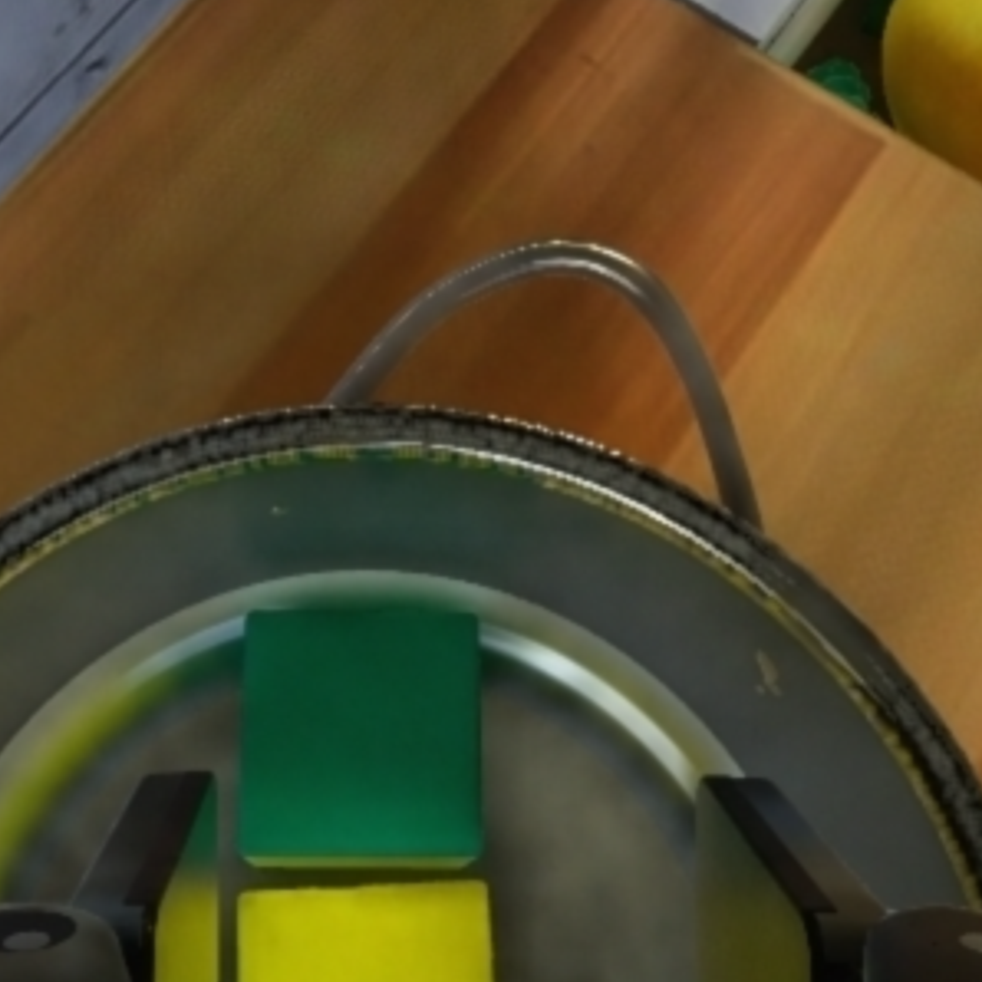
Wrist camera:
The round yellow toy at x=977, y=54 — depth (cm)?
30.1 cm.

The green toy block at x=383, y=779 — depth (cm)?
17.1 cm.

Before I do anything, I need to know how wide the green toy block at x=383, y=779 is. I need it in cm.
2.9 cm.

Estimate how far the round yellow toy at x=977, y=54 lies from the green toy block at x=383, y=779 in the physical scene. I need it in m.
0.214 m.

